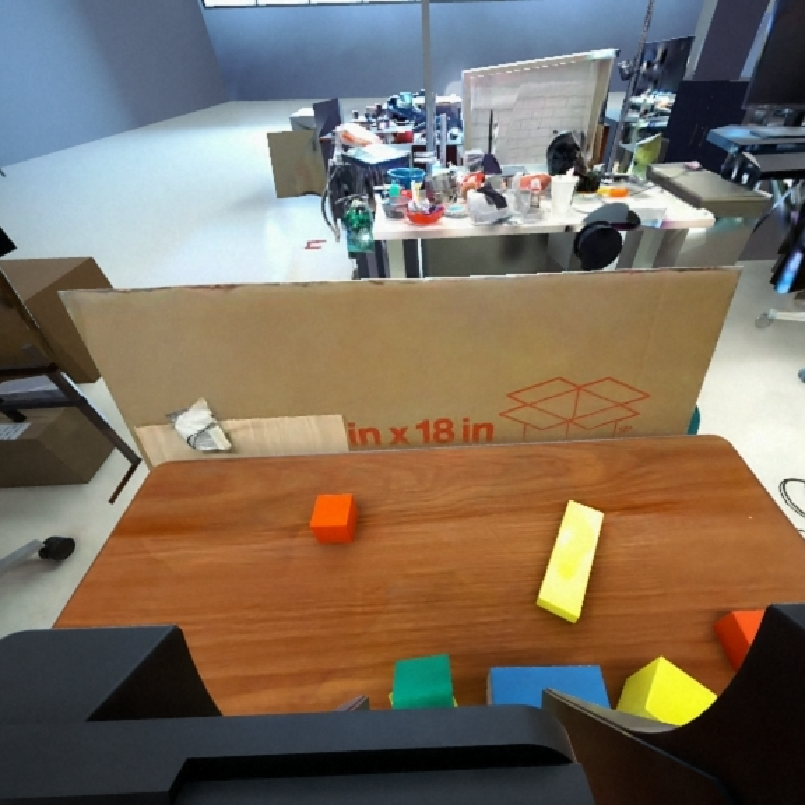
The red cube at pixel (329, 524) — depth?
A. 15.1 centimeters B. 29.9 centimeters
B
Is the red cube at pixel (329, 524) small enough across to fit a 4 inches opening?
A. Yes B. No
A
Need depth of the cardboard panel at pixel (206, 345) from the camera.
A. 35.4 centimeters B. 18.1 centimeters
A
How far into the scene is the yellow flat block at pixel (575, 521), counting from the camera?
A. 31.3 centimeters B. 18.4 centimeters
A
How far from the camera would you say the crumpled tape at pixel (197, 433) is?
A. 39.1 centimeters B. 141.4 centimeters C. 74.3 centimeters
A
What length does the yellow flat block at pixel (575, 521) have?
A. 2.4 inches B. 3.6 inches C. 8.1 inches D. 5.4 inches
B
